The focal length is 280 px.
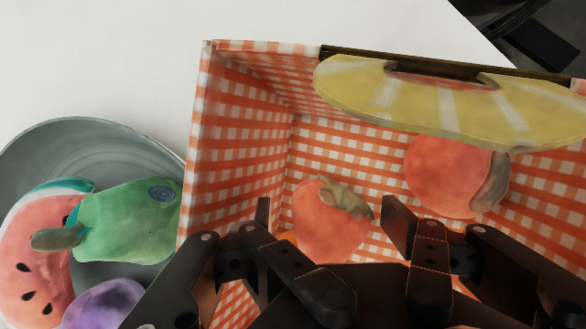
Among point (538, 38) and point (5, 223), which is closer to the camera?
point (5, 223)

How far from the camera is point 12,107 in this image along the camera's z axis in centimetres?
26.2

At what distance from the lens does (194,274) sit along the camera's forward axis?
9.2cm

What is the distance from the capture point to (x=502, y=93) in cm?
7.9

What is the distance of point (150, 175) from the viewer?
0.238m

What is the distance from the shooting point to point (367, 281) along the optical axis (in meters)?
0.091

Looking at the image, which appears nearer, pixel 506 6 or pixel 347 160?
pixel 347 160

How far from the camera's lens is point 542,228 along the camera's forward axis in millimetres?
134

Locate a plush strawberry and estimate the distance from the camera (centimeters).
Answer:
[332, 228], 14.8 centimeters

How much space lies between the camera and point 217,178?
0.136 meters

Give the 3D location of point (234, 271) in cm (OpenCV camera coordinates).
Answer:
(-2.5, 4.6, 11.8)

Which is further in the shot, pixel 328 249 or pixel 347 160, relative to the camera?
pixel 347 160

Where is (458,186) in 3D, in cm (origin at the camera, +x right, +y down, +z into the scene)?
(8.4, 1.1, 14.2)

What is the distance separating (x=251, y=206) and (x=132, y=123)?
5.72 inches

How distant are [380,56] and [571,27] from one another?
1069 mm

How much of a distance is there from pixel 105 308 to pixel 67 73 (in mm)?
200

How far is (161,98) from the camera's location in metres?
0.230

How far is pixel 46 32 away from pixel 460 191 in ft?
1.122
